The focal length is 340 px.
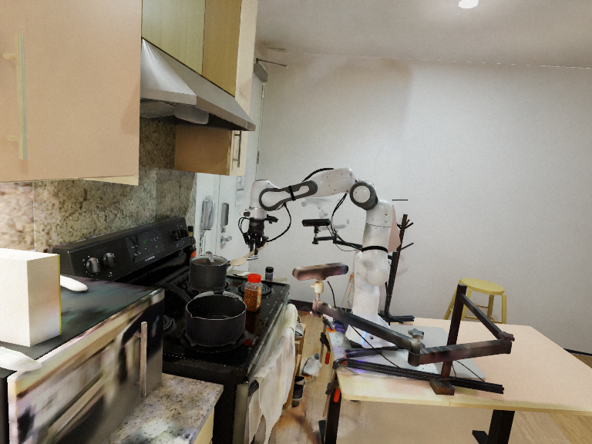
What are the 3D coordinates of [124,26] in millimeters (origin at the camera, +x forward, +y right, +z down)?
(820, -418, -477)

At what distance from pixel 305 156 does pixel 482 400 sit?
2.545 meters

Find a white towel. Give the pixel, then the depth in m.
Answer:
(274, 380), 1.160 m

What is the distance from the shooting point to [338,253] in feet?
11.281

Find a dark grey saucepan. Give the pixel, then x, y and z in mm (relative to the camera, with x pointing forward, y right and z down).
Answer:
[211, 280], at (1540, -387, 270)

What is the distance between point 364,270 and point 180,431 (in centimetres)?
85.9

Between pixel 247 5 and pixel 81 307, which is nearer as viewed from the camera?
pixel 81 307

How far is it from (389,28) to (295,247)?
6.888 feet

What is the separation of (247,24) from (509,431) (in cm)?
249.9

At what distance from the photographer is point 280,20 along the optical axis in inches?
98.91

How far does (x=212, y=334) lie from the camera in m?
1.079

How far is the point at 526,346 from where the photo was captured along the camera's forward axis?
1680mm

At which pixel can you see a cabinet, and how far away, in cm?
[244, 79], 173.8 cm

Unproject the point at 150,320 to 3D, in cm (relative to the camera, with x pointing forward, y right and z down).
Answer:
(90.3, -39.1, 26.4)

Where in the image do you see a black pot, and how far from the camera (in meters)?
[226,323], 1.086 meters

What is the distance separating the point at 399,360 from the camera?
56.41 inches

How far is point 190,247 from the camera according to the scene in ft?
6.015

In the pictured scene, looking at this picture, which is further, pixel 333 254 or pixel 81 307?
pixel 333 254

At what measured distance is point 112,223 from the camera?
52.31 inches

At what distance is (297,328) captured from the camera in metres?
2.143

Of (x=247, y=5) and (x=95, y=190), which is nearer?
(x=95, y=190)
